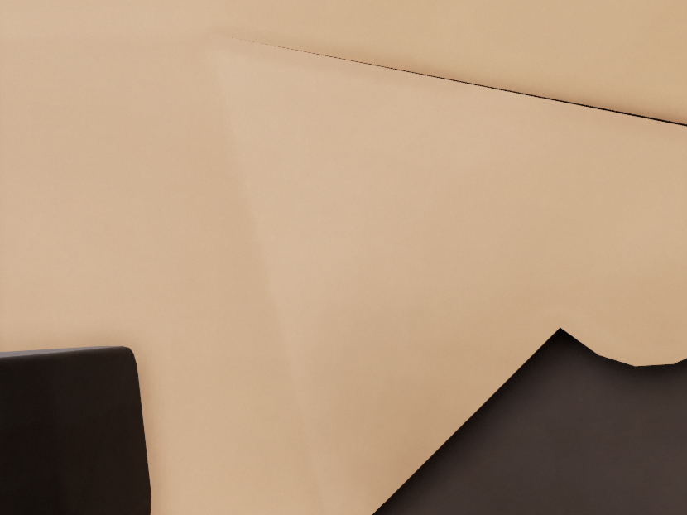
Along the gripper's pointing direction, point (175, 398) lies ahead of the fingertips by 19mm.
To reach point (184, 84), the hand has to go left.
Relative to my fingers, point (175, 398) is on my left.
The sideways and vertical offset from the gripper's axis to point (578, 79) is 13mm to the right and 23mm up.
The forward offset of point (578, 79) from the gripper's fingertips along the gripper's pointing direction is 25mm.
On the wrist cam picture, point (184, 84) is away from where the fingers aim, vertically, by 22mm up.
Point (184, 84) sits 91mm from the camera.
